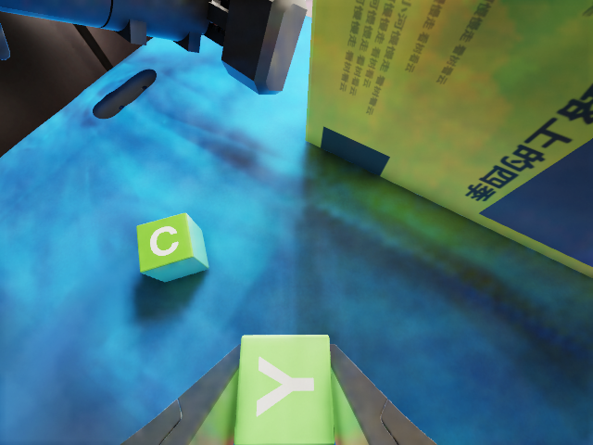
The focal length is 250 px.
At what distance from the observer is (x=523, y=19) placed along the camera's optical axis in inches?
3.66

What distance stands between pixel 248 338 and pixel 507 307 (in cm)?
17.0

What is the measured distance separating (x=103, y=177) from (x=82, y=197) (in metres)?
0.021

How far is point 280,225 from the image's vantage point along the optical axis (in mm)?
186

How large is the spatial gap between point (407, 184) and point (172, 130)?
20.0 cm

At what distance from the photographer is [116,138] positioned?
0.710ft

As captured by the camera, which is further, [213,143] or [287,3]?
[213,143]

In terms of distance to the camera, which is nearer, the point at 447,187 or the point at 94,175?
the point at 447,187

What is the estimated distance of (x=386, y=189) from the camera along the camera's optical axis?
19.9cm

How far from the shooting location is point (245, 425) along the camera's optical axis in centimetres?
7.6

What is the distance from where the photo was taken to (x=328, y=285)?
6.65 inches

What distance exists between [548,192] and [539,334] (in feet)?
0.289

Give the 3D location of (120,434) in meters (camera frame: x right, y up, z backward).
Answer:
(-0.094, -0.114, -0.136)

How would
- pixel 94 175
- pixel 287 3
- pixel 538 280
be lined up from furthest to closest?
pixel 94 175 → pixel 538 280 → pixel 287 3

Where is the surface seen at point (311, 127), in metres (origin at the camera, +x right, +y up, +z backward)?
(0.012, 0.074, -0.199)

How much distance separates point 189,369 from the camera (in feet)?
0.488

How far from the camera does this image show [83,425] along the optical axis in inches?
5.43
